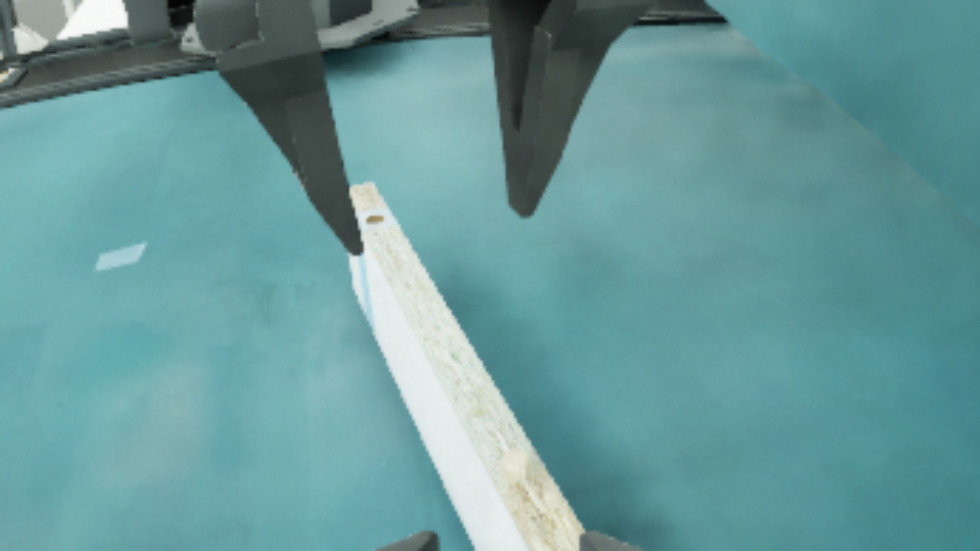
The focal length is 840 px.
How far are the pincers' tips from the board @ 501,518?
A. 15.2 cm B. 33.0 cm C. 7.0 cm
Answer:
C.
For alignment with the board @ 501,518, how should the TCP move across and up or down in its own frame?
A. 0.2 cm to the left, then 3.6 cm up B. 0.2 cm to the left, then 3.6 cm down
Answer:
B.
